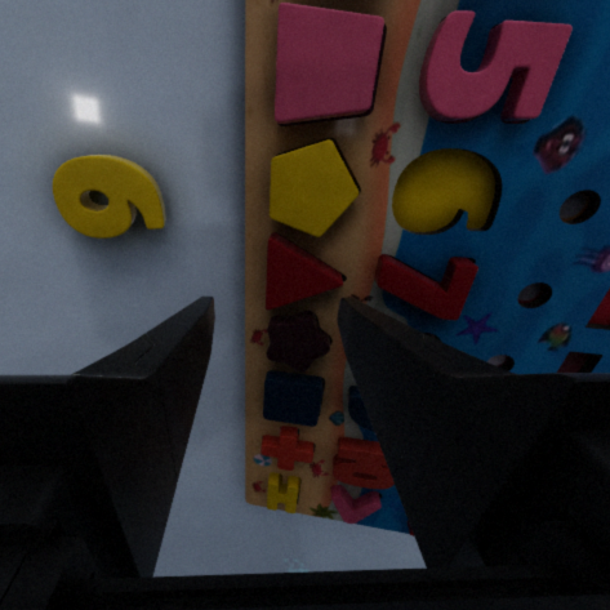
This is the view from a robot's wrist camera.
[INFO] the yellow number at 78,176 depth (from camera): 9 centimetres
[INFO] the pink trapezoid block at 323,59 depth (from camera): 9 centimetres
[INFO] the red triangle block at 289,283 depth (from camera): 13 centimetres
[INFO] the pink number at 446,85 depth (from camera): 10 centimetres
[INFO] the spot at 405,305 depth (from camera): 14 centimetres
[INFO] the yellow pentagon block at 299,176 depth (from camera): 11 centimetres
